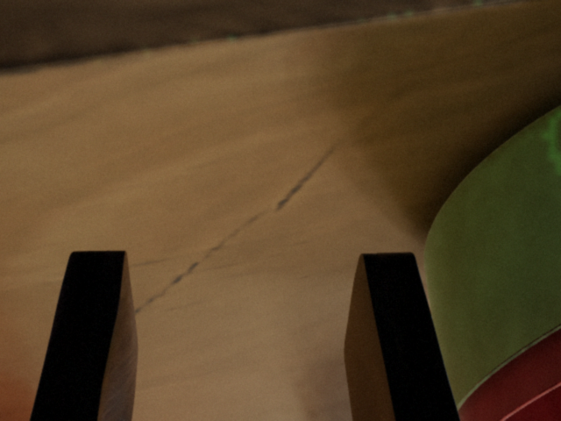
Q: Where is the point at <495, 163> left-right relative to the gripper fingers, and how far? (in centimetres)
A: Right by 5.5 centimetres.
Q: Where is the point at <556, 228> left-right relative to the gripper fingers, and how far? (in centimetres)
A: Right by 6.0 centimetres.
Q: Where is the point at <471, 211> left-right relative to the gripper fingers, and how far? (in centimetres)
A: Right by 5.1 centimetres.
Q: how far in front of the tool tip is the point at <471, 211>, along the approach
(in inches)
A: 2.2 inches.
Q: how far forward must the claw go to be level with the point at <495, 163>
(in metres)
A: 0.060 metres.
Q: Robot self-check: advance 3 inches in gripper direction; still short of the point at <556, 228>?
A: No.
